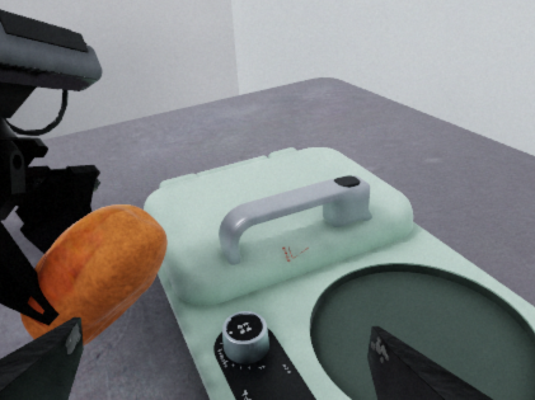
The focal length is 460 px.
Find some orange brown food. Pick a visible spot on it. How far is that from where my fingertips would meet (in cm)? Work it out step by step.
Where the fingertips would meet: pixel (226, 343), depth: about 12.4 cm
Orange brown food: pixel (123, 240), depth: about 22.1 cm
Ahead = object depth - fingertip depth = 22.1 - 12.4 = 9.7 cm
Right of the fingertips: about -5.2 cm
Down from the fingertips: about -1.8 cm
Distance = sqrt(ahead^2 + right^2 + down^2) = sqrt(9.7^2 + (-5.2)^2 + (-1.8)^2) = 11.2 cm
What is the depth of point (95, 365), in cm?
40.6
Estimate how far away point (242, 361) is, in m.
0.321
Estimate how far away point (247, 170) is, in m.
0.508
